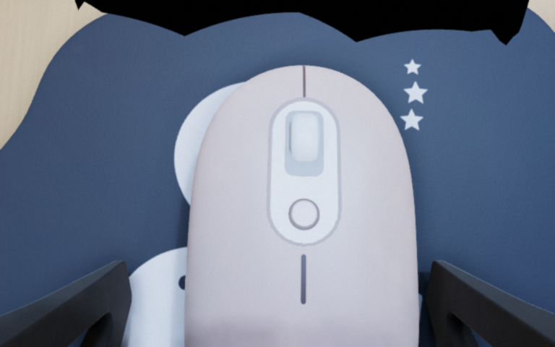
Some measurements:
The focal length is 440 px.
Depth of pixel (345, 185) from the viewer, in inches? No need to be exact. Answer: Looks like 4 inches.
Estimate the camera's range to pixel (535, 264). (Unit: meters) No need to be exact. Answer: Pixel (535, 264) sits about 0.13 meters away.
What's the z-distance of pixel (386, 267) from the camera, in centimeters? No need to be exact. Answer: It's about 11 centimeters away.
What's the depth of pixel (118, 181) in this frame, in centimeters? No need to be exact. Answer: It's roughly 14 centimeters from the lens.
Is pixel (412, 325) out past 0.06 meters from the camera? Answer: Yes
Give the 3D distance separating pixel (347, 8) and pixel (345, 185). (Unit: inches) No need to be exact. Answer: approx 4 inches
